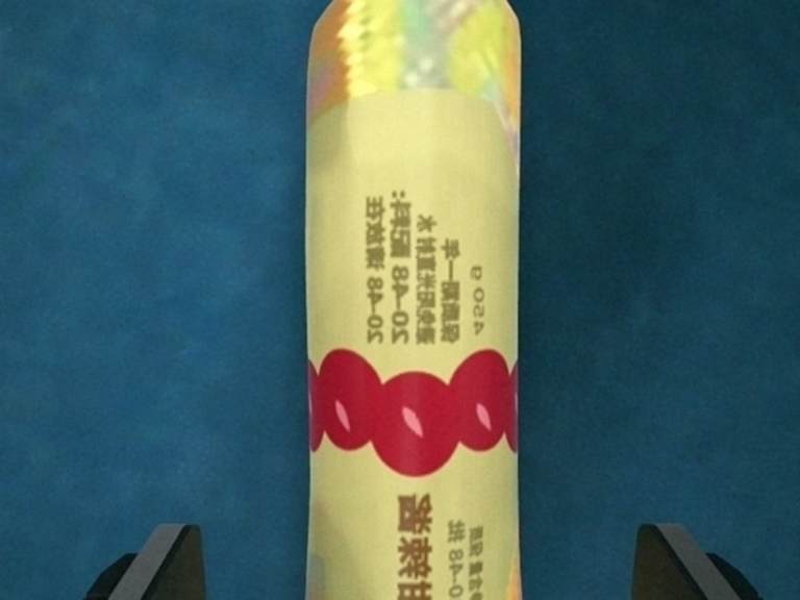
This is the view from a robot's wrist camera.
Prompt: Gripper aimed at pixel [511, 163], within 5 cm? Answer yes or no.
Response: No.

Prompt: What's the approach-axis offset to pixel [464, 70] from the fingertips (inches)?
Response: 2.0 in along the approach axis.

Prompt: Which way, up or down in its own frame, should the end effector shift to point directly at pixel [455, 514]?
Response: The gripper should go down.

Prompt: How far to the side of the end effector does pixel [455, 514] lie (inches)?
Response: 0.4 in right, approximately.

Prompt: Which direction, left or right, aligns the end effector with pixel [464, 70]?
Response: It's right for pixel [464, 70].

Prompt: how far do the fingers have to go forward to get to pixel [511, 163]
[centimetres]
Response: Roughly 6.0 cm.

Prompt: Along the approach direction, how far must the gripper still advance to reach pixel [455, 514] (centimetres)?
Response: Roughly 2.9 cm.

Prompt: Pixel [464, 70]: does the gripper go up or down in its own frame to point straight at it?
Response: Move up.

